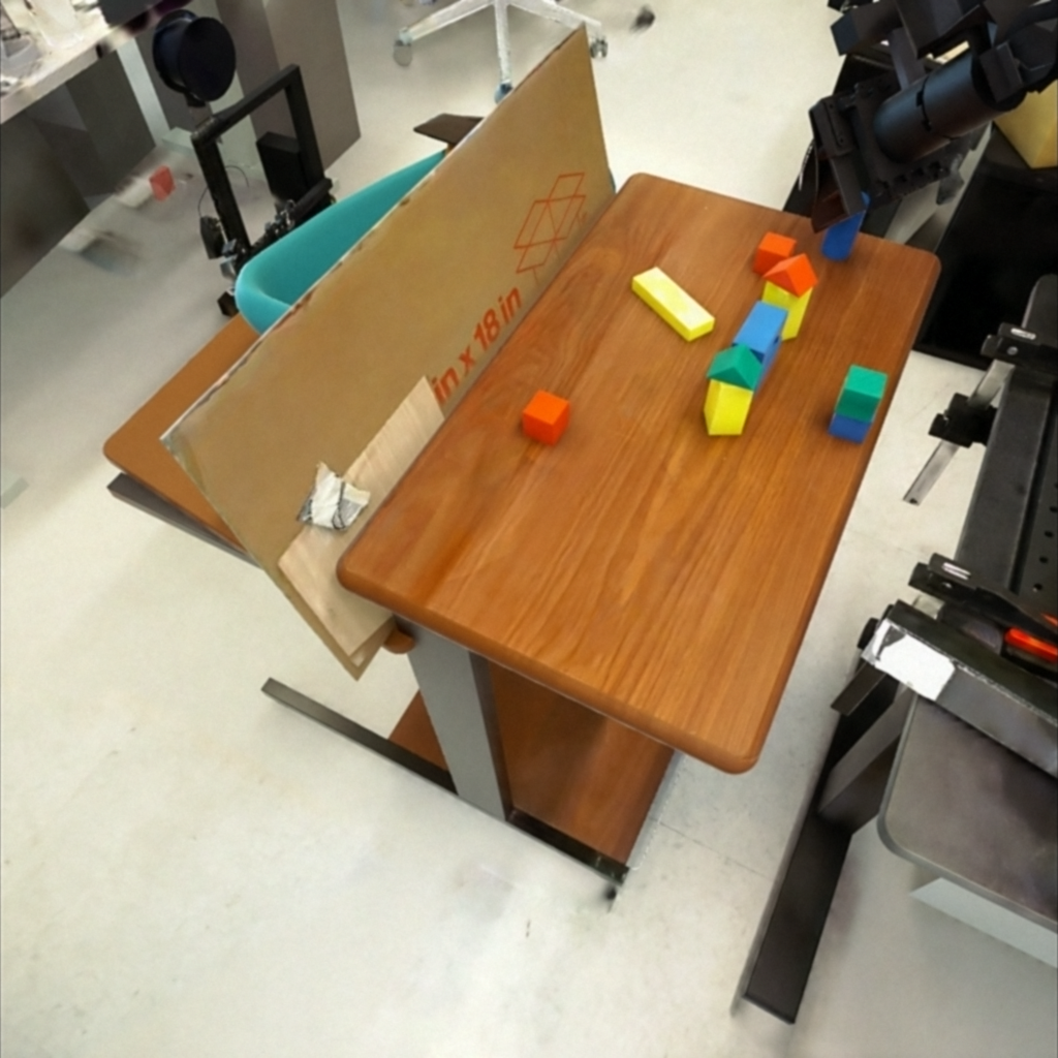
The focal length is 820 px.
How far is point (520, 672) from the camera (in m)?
0.60
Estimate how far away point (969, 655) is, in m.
0.56
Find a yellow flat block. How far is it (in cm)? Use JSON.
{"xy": [661, 285], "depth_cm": 79.4}
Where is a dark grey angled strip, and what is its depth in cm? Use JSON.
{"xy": [981, 684], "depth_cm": 54.2}
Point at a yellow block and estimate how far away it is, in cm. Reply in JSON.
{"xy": [721, 400], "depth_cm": 67.0}
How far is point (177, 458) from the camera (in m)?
0.53
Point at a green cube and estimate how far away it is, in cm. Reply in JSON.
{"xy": [864, 391], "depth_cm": 65.2}
